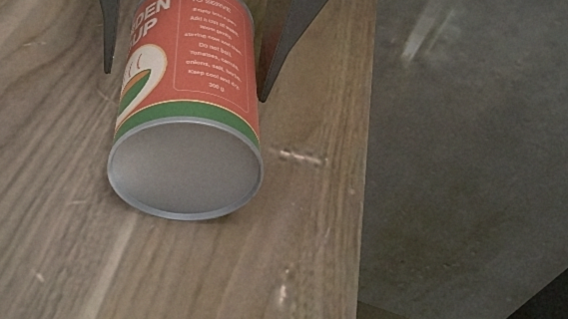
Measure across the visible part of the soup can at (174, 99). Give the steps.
True size ≈ 6.2 cm
Opposite edges: (120, 99), (257, 99)
Size in pixels = 257 - 120 = 137 px
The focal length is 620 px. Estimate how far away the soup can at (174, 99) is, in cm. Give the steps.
Distance = focal length · true size / size in pixels = 620 · 6.2 / 137 = 28.1 cm
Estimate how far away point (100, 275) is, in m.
0.26
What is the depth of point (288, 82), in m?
0.38
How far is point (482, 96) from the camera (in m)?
0.93
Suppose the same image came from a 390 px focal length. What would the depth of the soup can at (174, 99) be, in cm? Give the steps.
Distance = focal length · true size / size in pixels = 390 · 6.2 / 137 = 17.6 cm
